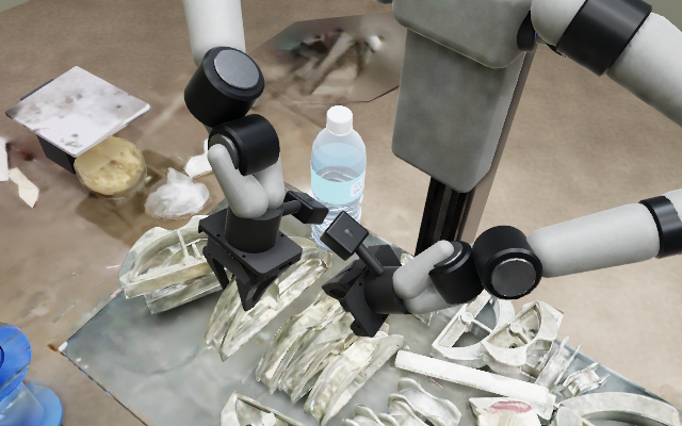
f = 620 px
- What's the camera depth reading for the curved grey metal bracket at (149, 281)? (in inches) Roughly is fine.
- 33 inches
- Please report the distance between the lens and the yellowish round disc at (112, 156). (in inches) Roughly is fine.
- 89 inches
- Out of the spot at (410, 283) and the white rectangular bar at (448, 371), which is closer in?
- The spot at (410, 283)
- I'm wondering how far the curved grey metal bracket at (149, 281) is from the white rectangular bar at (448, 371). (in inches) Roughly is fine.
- 17 inches
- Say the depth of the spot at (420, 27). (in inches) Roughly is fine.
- 34 inches
